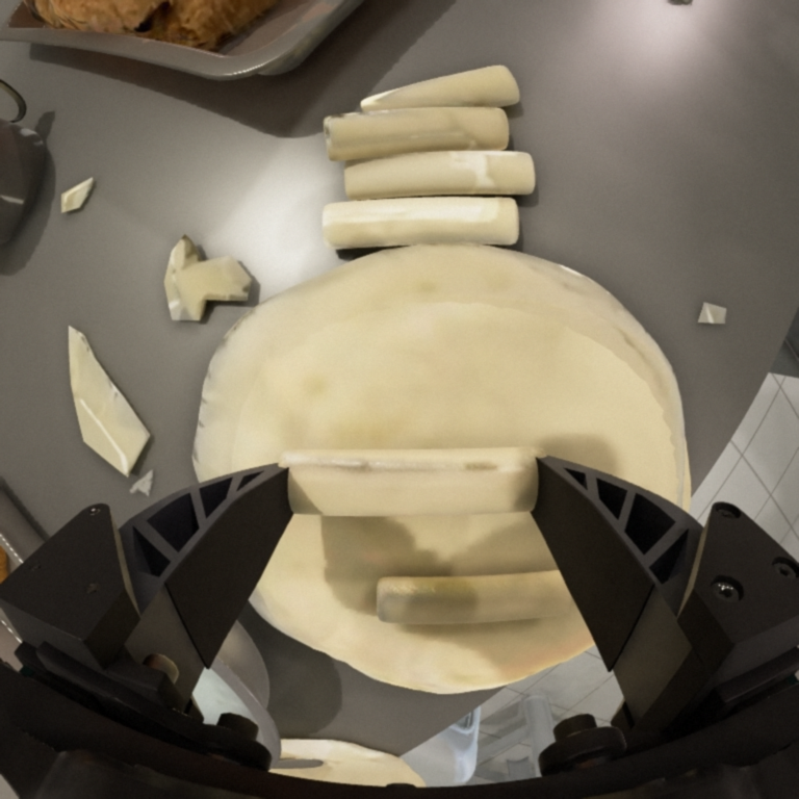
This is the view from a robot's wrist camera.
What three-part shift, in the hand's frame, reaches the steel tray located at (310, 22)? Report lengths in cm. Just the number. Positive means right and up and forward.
-4.2, 17.3, 4.0
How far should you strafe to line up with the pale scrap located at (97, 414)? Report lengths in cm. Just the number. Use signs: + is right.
-18.0
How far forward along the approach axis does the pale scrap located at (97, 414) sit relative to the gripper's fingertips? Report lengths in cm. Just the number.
5.7
